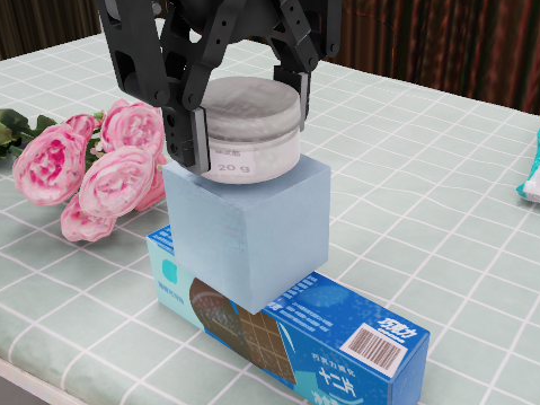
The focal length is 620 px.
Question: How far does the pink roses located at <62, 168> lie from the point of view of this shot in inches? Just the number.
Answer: 20.0

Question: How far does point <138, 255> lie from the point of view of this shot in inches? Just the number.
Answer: 21.0

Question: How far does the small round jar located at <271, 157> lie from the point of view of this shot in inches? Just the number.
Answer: 13.6

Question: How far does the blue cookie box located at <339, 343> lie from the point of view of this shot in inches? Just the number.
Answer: 13.8

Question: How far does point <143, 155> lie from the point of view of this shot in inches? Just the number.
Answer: 19.3

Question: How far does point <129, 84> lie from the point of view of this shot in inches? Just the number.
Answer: 12.3

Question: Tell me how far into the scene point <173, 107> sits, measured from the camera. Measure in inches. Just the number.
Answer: 12.7

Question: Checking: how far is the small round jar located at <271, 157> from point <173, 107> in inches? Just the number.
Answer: 2.2

